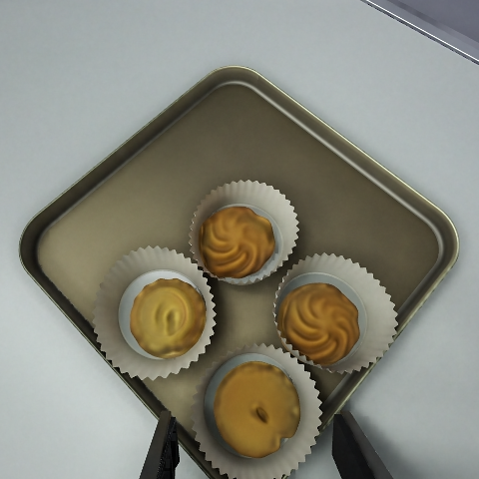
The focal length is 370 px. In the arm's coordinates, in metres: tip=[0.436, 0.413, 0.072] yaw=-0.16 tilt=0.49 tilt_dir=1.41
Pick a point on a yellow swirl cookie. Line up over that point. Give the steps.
Yellow swirl cookie: pixel (172, 303)
Spot straight below the gripper: (250, 424)
Gap right in the picture ≈ -0.039 m
Gap up in the picture ≈ 0.056 m
Picture right, in the arm's axes = (cos(yaw), sin(yaw)) = (cos(-0.16), sin(-0.16)) = (0.987, -0.159)
Picture up, in the arm's axes = (-sin(yaw), cos(yaw)) = (0.159, 0.987)
Move = gap right * picture right + gap up * picture up = -0.039 * (0.987, -0.159) + 0.056 * (0.159, 0.987) = (-0.030, 0.061) m
Goal = tip + move = (0.436, 0.413) + (-0.030, 0.061) = (0.406, 0.474) m
Length of the move = sqrt((-0.030)^2 + 0.061^2) = 0.068 m
Lined up already (within 0.02 m)? 0.068 >= 0.02, so no
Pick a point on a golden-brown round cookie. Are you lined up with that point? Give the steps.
Golden-brown round cookie: pixel (265, 400)
Spot straight below the gripper: (250, 424)
Gap right in the picture ≈ 0.007 m
Gap up in the picture ≈ 0.010 m
Picture right, in the arm's axes = (cos(yaw), sin(yaw)) = (cos(-0.16), sin(-0.16)) = (0.987, -0.159)
Picture up, in the arm's axes = (-sin(yaw), cos(yaw)) = (0.159, 0.987)
Move = gap right * picture right + gap up * picture up = 0.007 * (0.987, -0.159) + 0.010 * (0.159, 0.987) = (0.008, 0.009) m
Goal = tip + move = (0.436, 0.413) + (0.008, 0.009) = (0.444, 0.422) m
Length of the move = sqrt(0.008^2 + 0.009^2) = 0.012 m
Lined up (within 0.02 m)? 0.012 < 0.02, so yes
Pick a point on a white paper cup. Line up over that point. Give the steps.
White paper cup: pixel (150, 270)
Spot straight below the gripper: (250, 424)
Gap right in the picture ≈ -0.055 m
Gap up in the picture ≈ 0.077 m
Picture right, in the arm's axes = (cos(yaw), sin(yaw)) = (cos(-0.16), sin(-0.16)) = (0.987, -0.159)
Picture up, in the arm's axes = (-sin(yaw), cos(yaw)) = (0.159, 0.987)
Move = gap right * picture right + gap up * picture up = -0.055 * (0.987, -0.159) + 0.077 * (0.159, 0.987) = (-0.042, 0.085) m
Goal = tip + move = (0.436, 0.413) + (-0.042, 0.085) = (0.394, 0.498) m
Length of the move = sqrt((-0.042)^2 + 0.085^2) = 0.095 m
Lined up already (within 0.02 m)? 0.095 >= 0.02, so no
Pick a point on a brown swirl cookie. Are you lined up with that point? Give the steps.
Brown swirl cookie: pixel (231, 237)
Spot straight below the gripper: (250, 424)
Gap right in the picture ≈ -0.009 m
Gap up in the picture ≈ 0.093 m
Picture right, in the arm's axes = (cos(yaw), sin(yaw)) = (cos(-0.16), sin(-0.16)) = (0.987, -0.159)
Picture up, in the arm's axes = (-sin(yaw), cos(yaw)) = (0.159, 0.987)
Move = gap right * picture right + gap up * picture up = -0.009 * (0.987, -0.159) + 0.093 * (0.159, 0.987) = (0.006, 0.093) m
Goal = tip + move = (0.436, 0.413) + (0.006, 0.093) = (0.442, 0.506) m
Length of the move = sqrt(0.006^2 + 0.093^2) = 0.093 m
Lined up (within 0.02 m)? 0.093 >= 0.02, so no
